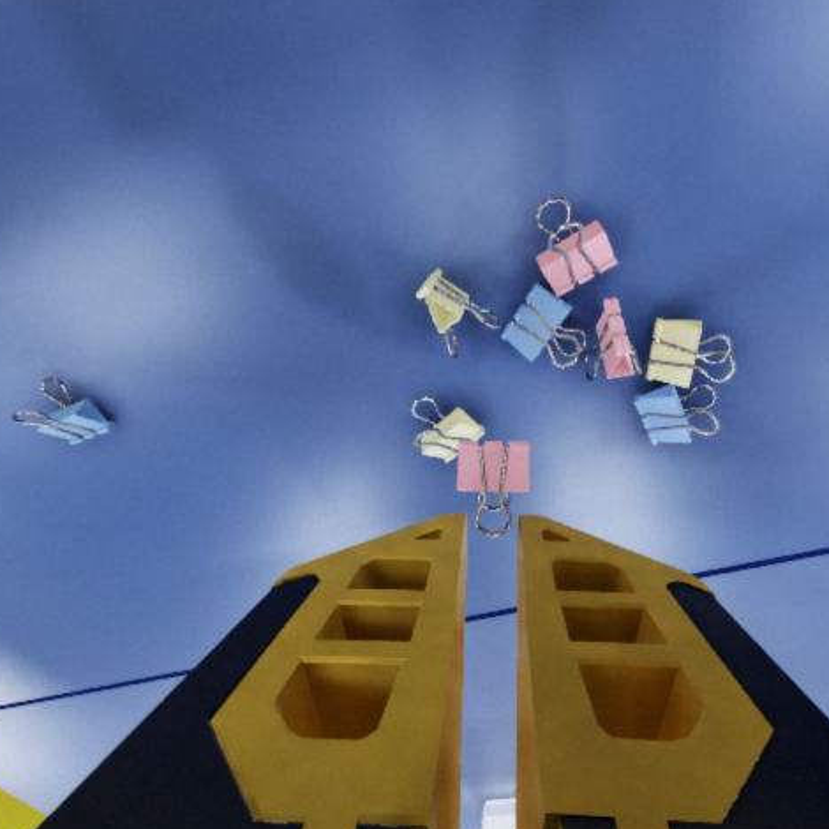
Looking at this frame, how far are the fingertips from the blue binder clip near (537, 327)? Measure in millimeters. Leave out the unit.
45
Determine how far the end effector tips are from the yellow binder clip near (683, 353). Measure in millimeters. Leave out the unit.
58
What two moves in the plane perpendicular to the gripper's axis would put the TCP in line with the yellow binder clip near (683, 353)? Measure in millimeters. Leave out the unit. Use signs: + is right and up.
[43, 29]
